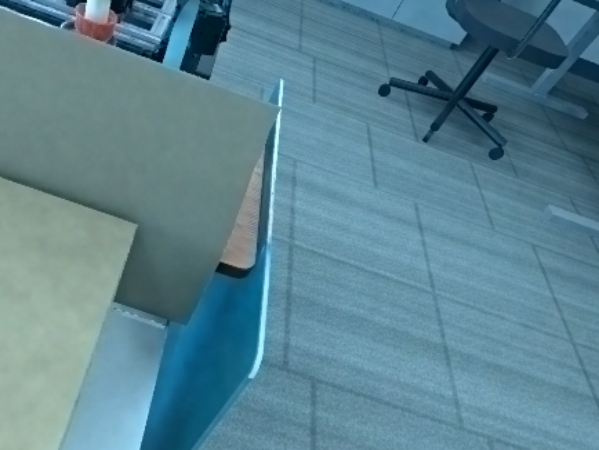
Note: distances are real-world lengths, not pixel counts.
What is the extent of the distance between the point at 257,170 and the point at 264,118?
0.251m

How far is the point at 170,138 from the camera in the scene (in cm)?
44.7

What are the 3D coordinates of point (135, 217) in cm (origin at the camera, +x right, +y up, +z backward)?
(-15.6, 0.7, -49.6)

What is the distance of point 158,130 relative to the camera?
44.2cm

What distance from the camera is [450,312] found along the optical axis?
6.207 ft

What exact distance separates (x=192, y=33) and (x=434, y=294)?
154.3cm

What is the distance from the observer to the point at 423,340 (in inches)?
68.14

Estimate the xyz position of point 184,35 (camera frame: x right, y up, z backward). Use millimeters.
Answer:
(-113, 175, -523)

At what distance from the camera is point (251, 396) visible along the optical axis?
1.286 metres

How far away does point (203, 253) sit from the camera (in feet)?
1.718

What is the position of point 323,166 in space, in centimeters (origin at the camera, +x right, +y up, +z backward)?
(6.0, 21.1, -223.8)

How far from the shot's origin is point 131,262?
53.1cm

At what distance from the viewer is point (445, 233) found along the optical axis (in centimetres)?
223.9

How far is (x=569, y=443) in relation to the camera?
1680 mm
